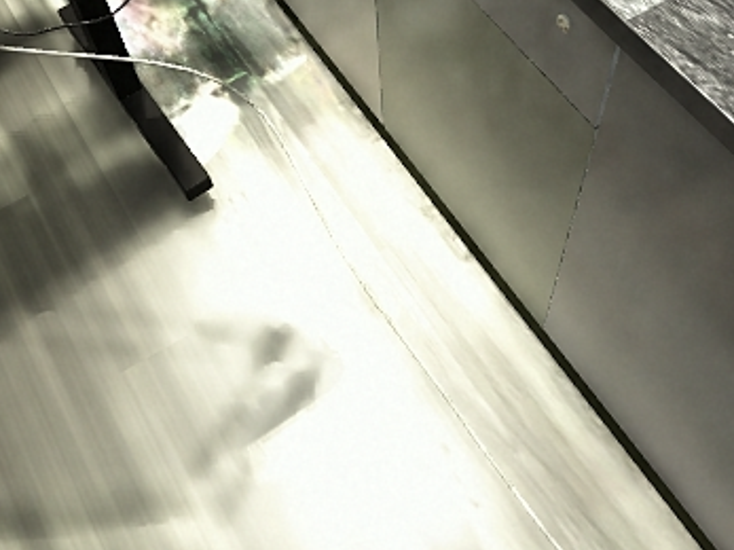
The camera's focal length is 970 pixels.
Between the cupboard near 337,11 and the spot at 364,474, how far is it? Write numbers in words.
eighty-five centimetres
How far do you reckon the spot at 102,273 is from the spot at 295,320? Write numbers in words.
thirty-nine centimetres
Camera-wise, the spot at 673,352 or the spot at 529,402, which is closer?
the spot at 673,352
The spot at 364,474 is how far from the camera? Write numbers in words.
one hundred sixty-four centimetres
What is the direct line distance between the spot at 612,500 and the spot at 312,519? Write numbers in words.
forty-eight centimetres
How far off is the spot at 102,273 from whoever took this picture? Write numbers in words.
one hundred eighty-two centimetres
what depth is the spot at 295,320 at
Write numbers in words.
one hundred seventy-seven centimetres
